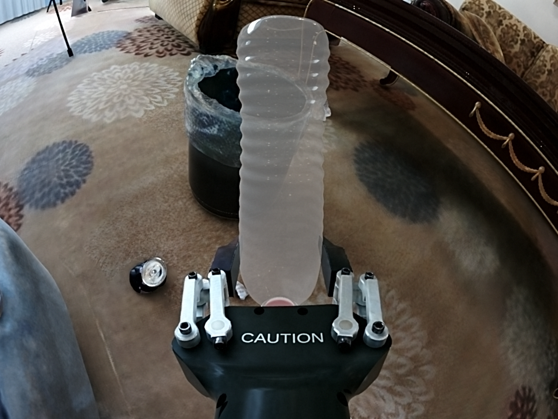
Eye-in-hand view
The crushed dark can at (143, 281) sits 442 mm from the camera.
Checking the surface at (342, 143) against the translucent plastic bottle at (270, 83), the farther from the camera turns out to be the surface at (342, 143).
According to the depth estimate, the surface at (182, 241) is 542 mm from the camera.
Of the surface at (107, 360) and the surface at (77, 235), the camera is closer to the surface at (107, 360).
